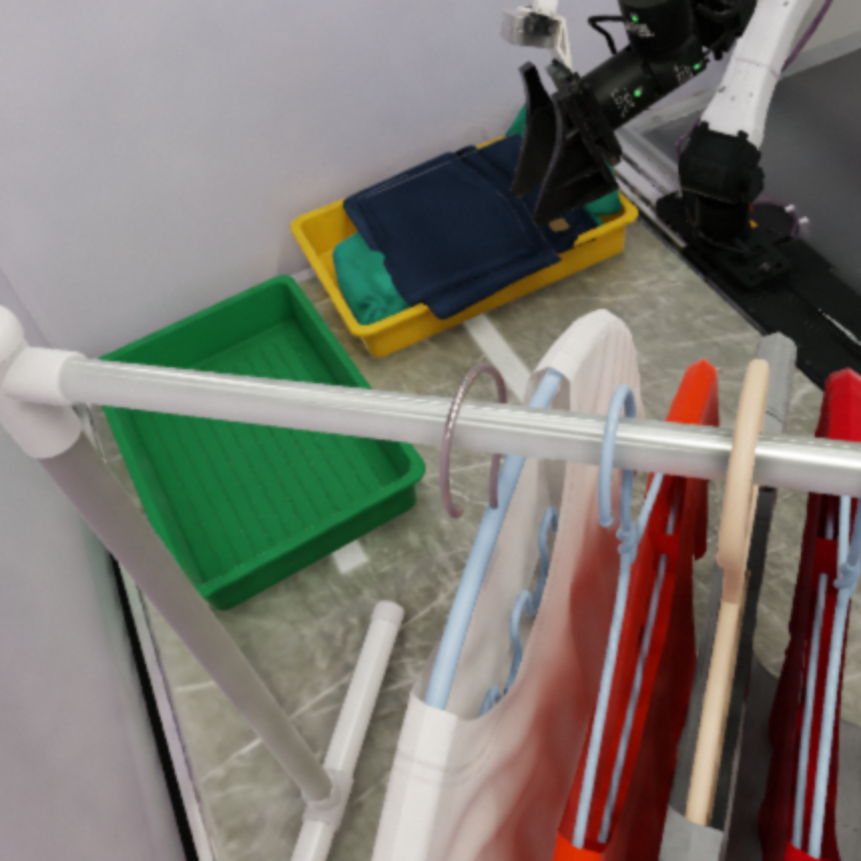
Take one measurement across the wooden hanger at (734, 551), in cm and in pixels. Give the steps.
Real size ≈ 16.0 cm
Edges: (695, 822), (762, 359)
Size in the image = √((762 − 695)² + (822 − 359)²) = 468 px
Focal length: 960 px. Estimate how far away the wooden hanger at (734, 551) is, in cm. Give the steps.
Distance = focal length × real size / size in the image = 960 × 16.0 / 468 = 32.8 cm
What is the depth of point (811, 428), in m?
0.984
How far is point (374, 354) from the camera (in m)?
1.116
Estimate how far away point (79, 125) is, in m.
1.040
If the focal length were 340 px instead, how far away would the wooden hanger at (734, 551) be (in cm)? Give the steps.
Distance = focal length × real size / size in the image = 340 × 16.0 / 468 = 11.6 cm
